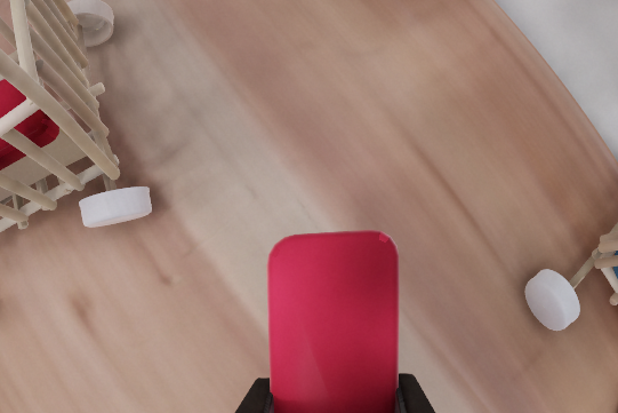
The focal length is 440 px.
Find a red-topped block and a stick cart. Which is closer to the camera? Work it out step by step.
Red-topped block: pixel (342, 383), depth ≈ 8.7 cm
Stick cart: pixel (69, 63), depth ≈ 14.3 cm
Comparison: 8.7 < 14.3
Closer to the camera: red-topped block
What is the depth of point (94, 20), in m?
0.189
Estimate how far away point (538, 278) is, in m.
0.192
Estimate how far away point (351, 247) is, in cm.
9.0
